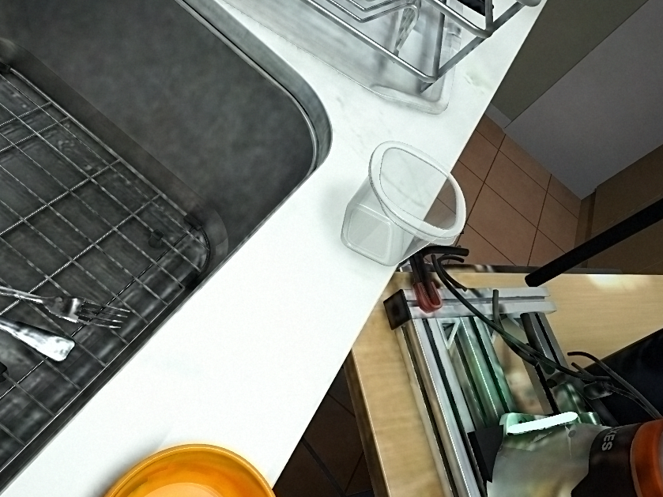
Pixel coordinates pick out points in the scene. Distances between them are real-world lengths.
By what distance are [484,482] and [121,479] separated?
1.363ft

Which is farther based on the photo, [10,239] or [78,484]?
[10,239]

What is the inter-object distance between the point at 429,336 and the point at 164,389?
389 mm

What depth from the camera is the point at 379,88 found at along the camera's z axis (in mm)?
424

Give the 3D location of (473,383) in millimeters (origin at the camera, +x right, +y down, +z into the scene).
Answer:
(172, 164, 566)

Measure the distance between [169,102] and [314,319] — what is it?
0.305 metres

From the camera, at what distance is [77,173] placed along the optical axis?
1.614 feet

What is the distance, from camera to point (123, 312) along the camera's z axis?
444 millimetres

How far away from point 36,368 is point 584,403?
2.049 feet

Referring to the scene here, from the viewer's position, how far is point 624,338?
0.792 m

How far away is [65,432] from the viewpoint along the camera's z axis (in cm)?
18.4

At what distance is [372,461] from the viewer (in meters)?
0.481

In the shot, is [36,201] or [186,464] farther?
[36,201]

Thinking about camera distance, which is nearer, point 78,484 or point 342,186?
point 78,484

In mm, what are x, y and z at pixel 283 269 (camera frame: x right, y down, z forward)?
(-29, 12, 277)

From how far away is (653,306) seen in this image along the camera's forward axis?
2.928ft

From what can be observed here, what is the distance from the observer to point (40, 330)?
15.09 inches
